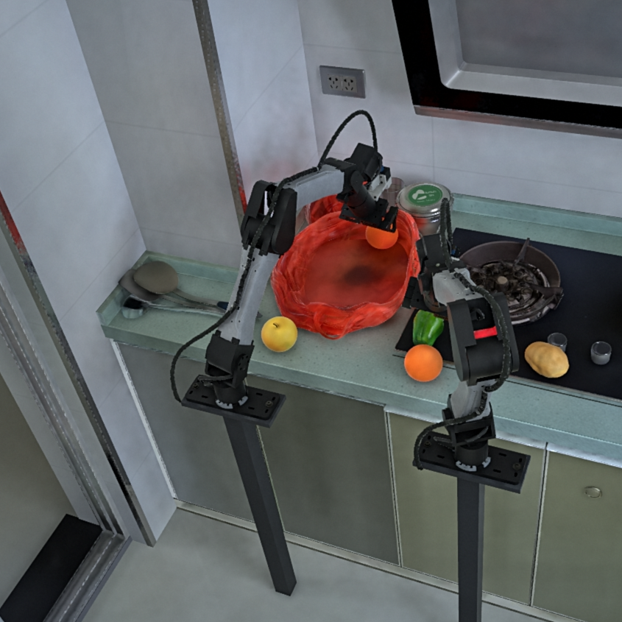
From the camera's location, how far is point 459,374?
4.584 ft

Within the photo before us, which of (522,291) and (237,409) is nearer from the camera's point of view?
(237,409)

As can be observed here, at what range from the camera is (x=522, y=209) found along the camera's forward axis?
219.0 cm

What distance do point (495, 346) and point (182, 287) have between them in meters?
1.019

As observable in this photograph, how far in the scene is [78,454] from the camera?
2326 mm

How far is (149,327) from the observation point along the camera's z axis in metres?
2.094

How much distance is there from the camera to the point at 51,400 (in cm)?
218.0

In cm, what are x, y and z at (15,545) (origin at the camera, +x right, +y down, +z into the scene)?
(-87.5, 69.4, 262.8)

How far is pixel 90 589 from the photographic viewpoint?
2.452 meters

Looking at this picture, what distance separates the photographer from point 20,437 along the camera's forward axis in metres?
2.939

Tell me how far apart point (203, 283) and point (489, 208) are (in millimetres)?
736

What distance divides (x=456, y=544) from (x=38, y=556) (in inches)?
47.78

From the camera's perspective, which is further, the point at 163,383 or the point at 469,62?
the point at 163,383

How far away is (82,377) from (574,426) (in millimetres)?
1115

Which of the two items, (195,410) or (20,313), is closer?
(20,313)

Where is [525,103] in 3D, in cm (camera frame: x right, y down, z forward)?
(45.5, -43.9, 188.8)

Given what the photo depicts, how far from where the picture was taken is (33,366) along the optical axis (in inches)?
82.46
